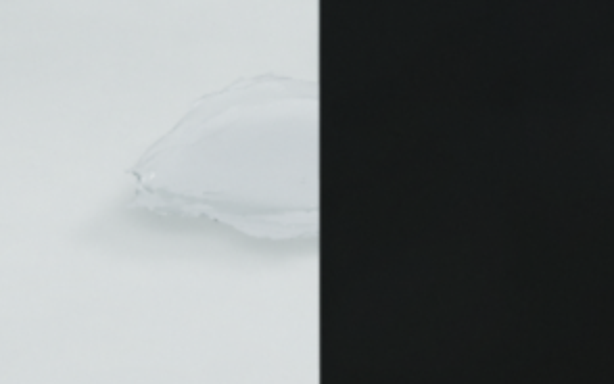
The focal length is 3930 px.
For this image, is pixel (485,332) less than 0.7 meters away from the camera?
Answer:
No
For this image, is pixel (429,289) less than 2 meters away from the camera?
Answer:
Yes
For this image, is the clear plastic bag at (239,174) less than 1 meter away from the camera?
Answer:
No
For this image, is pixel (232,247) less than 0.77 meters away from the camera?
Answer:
No
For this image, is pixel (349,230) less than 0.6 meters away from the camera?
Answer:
No
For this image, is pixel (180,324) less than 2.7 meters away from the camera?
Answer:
Yes
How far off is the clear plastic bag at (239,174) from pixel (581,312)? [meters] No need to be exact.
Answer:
About 0.7 meters
